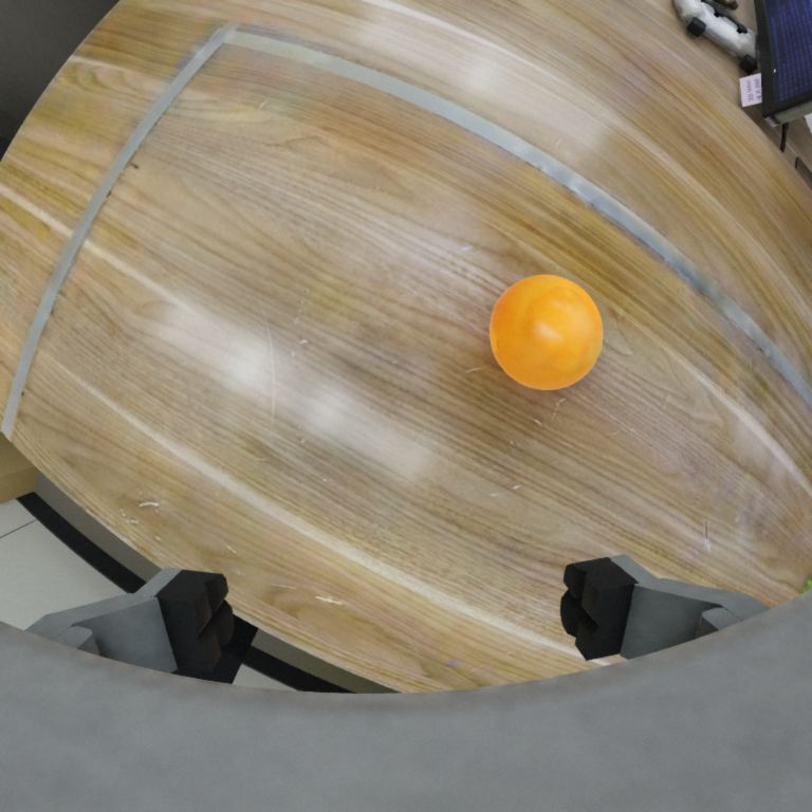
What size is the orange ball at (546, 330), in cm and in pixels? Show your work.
Physical size ≈ 7.3 cm
Opposite edges: (546, 274), (546, 390)
Size in pixels = 390 − 274 = 116 px
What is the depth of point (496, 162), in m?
0.293
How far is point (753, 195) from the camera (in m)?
0.302
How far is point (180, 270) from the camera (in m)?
0.292
